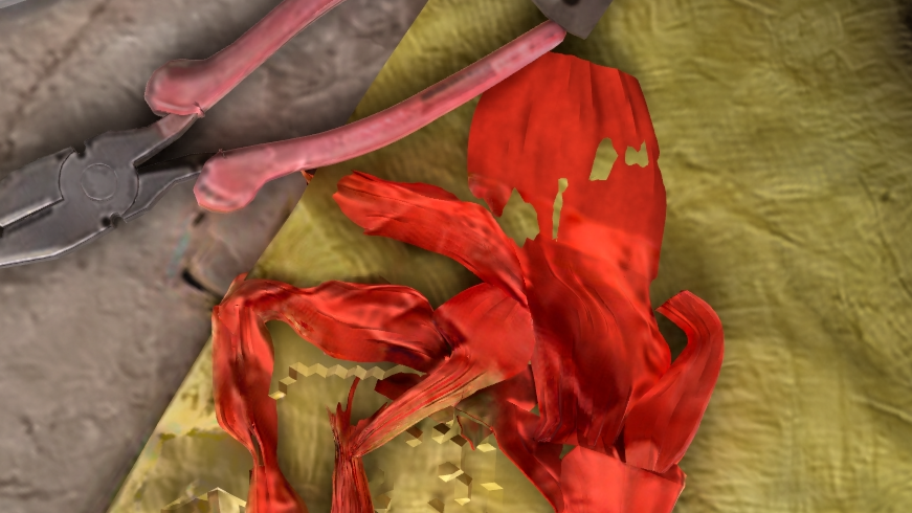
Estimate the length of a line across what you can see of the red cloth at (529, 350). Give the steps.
Real size ≈ 16.0 cm
Opposite edges: (211, 350), (724, 350)
Size in pixels = 724 - 211 = 513 px
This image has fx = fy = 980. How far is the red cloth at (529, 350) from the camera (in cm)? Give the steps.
Depth = focal length * real size / size in pixels = 980 * 16.0 / 513 = 30.6 cm
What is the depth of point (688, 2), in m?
0.332
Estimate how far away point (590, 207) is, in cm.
31.7
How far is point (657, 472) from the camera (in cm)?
29.8
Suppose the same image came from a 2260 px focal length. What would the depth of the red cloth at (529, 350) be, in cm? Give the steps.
Depth = focal length * real size / size in pixels = 2260 * 16.0 / 513 = 70.5 cm
